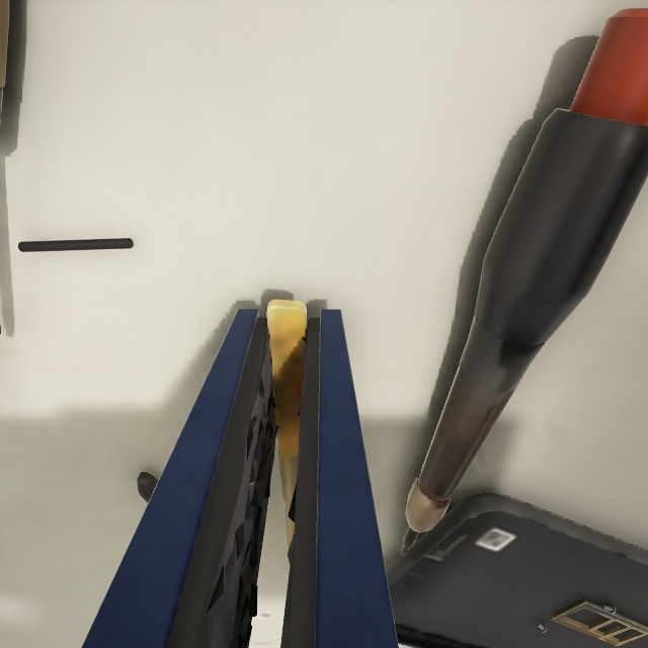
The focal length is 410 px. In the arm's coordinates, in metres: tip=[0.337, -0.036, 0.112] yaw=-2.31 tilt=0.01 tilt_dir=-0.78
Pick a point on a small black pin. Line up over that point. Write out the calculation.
Small black pin: pixel (37, 247)
Where the gripper would land: (295, 337)
Error right in the image: about -0.048 m
Error up in the image: about 0.021 m
Image right, in the arm's axes = (cos(yaw), sin(yaw)) = (cos(-2.31), sin(-2.31)) = (-0.674, -0.739)
Image up, in the arm's axes = (-sin(yaw), cos(yaw)) = (0.739, -0.674)
Move = error right * image right + error up * image up = -0.048 * (-0.674, -0.739) + 0.021 * (0.739, -0.674) = (0.048, 0.021) m
New position = tip + move = (0.337, -0.036) + (0.048, 0.021) = (0.385, -0.015) m
Distance to move = sqrt(0.048^2 + 0.021^2) = 0.052 m
Lined up already (within 0.02 m)? 0.052 >= 0.02, so no
